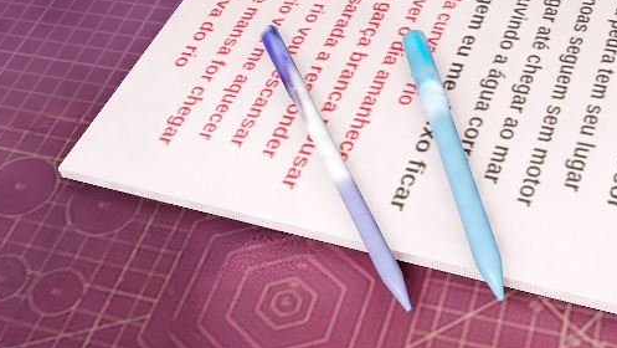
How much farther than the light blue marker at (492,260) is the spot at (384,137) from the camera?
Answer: 5.2 centimetres
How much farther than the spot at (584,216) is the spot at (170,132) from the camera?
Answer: 5.2 centimetres
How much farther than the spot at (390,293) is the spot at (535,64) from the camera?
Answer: 5.0 centimetres
